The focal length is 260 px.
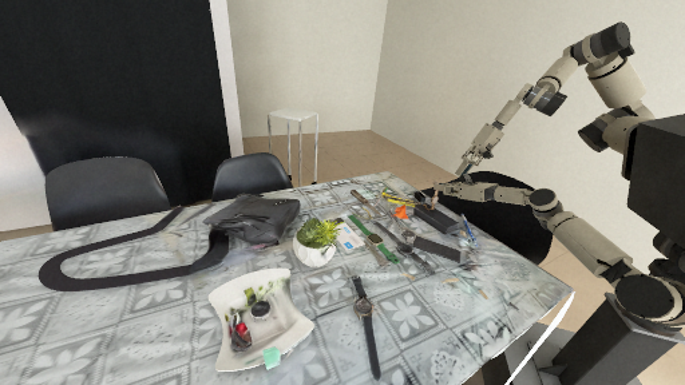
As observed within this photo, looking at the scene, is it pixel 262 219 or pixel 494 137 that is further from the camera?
pixel 494 137

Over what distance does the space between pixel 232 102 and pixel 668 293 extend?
7.810 ft

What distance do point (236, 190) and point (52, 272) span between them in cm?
63.8

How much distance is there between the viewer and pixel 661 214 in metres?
0.661

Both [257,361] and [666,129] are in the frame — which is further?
[666,129]

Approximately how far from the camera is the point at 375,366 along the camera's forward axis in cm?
50.2

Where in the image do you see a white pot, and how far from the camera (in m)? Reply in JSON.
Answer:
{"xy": [317, 241], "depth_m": 0.663}

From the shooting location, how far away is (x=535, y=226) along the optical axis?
1.137 meters

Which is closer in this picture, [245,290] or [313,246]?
[245,290]

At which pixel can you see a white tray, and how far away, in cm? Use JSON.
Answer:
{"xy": [284, 310], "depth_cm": 58.9}

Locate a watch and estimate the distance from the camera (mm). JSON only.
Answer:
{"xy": [367, 308], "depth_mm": 603}

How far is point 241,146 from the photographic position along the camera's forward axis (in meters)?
2.286

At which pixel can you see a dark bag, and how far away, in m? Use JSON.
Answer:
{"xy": [277, 214], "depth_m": 0.797}

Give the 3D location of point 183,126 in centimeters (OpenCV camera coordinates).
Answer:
(-123.9, -51.8, 199.7)

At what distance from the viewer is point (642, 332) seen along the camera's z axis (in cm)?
73.3

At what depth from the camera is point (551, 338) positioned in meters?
1.129

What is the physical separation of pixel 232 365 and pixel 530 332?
1290 mm

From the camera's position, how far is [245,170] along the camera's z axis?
1.209 m

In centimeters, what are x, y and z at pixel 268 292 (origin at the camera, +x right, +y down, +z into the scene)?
(-18.1, 24.4, 62.4)

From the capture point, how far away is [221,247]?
72.9 centimetres

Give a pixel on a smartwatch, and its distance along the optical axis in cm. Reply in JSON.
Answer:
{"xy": [377, 243], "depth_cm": 81.1}

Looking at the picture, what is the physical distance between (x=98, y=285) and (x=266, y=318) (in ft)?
1.378
